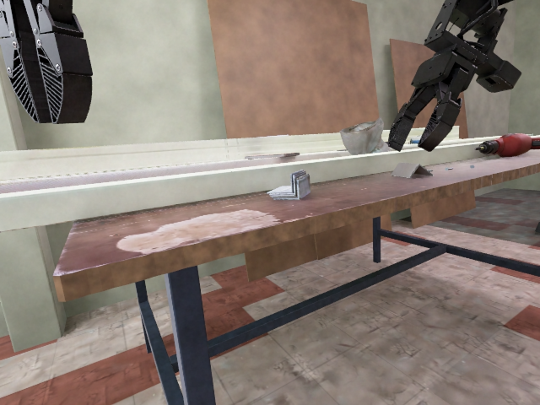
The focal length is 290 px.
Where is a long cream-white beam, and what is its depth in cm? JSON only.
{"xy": [161, 195], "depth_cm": 38.6}
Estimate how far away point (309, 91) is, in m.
2.210
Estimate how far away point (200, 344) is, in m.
0.409
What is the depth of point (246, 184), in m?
0.444
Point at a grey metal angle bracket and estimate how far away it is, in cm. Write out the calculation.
Location: (400, 172)
Endpoints: (393, 170), (428, 170)
Apparent span = 428 - 393 = 35 px
Real span ≈ 6.2 cm
Depth = focal length · real span / apparent span = 290 · 6.2 / 35 = 51.4 cm
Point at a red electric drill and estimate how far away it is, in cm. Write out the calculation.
Location: (521, 144)
Endpoints: (507, 134), (507, 156)
Apparent span = 156 - 134 = 22 px
Real span ≈ 5.6 cm
Depth = focal length · real span / apparent span = 290 · 5.6 / 22 = 73.8 cm
